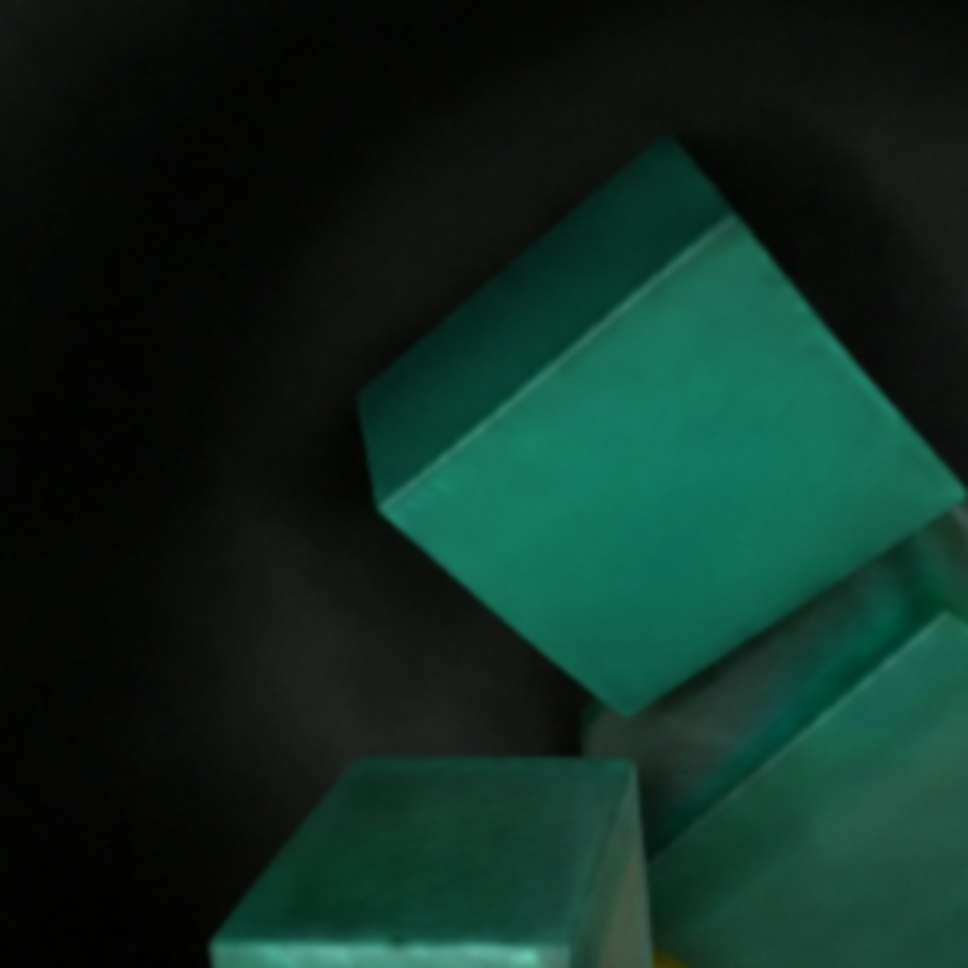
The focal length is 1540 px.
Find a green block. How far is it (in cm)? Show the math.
Position in the image: (764, 462)
Endpoints: (490, 280), (776, 623)
Size in the image = √((776 − 490)² + (623 − 280)²) = 447 px
Physical size ≈ 3.6 cm
Depth = focal length × physical size ÷ size in the image = 1540 × 3.6 ÷ 447 = 12.4 cm
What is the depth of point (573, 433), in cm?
11.2
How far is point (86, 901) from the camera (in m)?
0.142
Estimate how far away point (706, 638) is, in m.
0.127
